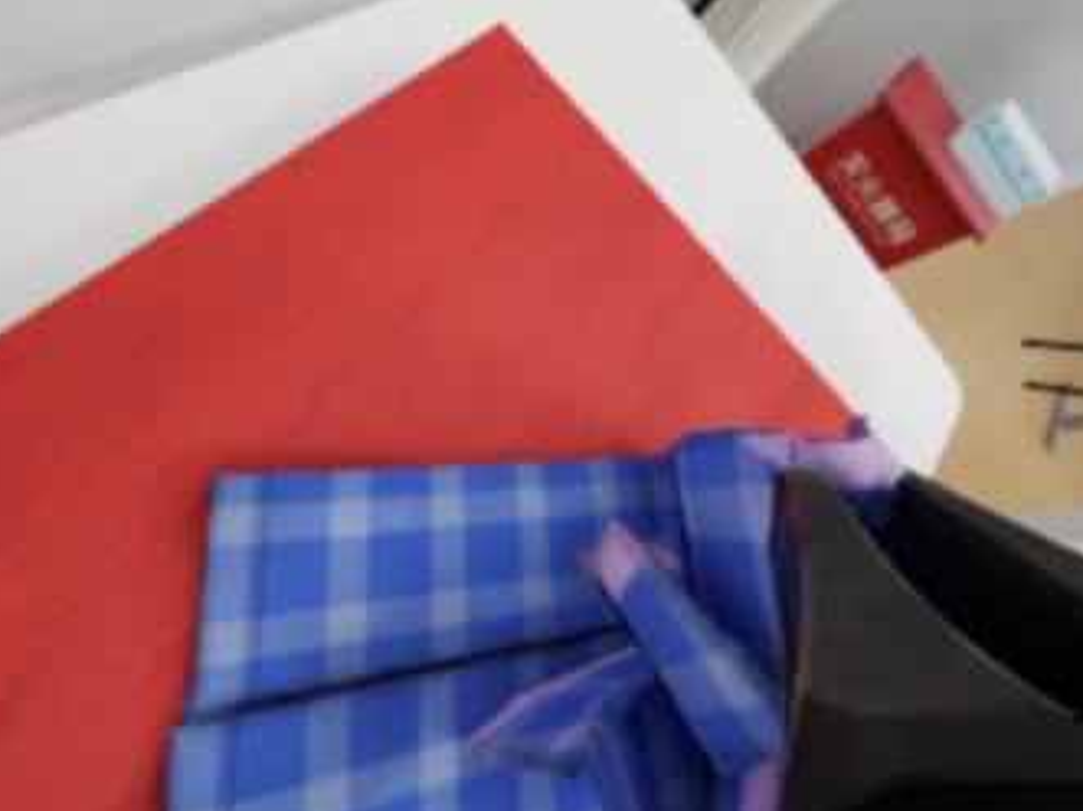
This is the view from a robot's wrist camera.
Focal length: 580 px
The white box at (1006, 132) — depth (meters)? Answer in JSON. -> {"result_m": 1.044}
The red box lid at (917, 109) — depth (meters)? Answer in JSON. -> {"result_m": 1.094}
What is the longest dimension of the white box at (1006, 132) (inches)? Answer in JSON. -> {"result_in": 7.3}
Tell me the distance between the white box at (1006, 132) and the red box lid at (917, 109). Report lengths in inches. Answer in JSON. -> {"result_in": 6.1}
